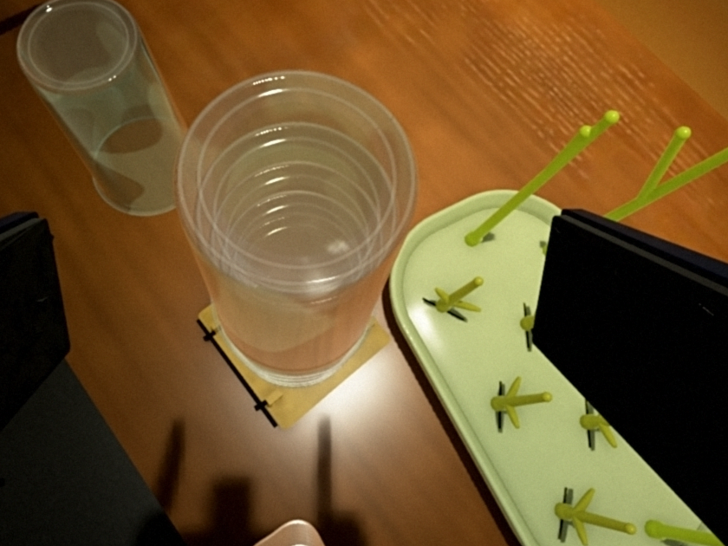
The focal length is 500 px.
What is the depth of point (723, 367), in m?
0.052
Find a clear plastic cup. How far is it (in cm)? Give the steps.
Location: (271, 215)
Edges: (194, 256), (419, 181)
Apparent size = √((419 − 194)² + (256 − 181)²) = 237 px
Real size ≈ 6.6 cm
Distance from the camera = focal length × real size / apparent size = 500 × 6.6 / 237 = 13.9 cm
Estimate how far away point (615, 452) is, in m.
0.357
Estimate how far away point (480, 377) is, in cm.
36.9
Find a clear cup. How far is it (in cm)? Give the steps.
Location: (135, 140)
Edges: (64, 133), (161, 72)
Apparent size = √((161 − 64)² + (133 − 72)²) = 115 px
Real size ≈ 7.4 cm
Distance from the camera = focal length × real size / apparent size = 500 × 7.4 / 115 = 32.2 cm
